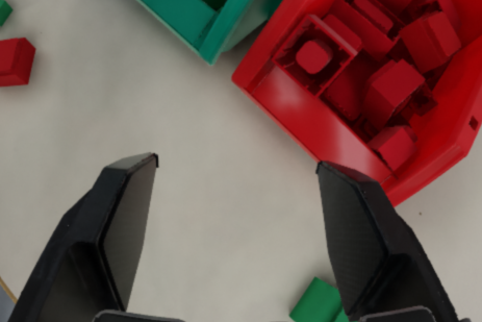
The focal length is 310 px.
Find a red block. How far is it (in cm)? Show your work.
Pixel: (314, 64)
Opposite edges: (290, 34), (336, 76)
Span in the image = √((336 − 290)² + (76 − 34)²) = 62 px
Actual span ≈ 3.0 cm
Distance from the camera = focal length × actual span / span in the image = 310 × 3.0 / 62 = 15.0 cm
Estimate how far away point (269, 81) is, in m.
0.168
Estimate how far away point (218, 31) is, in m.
0.164
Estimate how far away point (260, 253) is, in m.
0.182
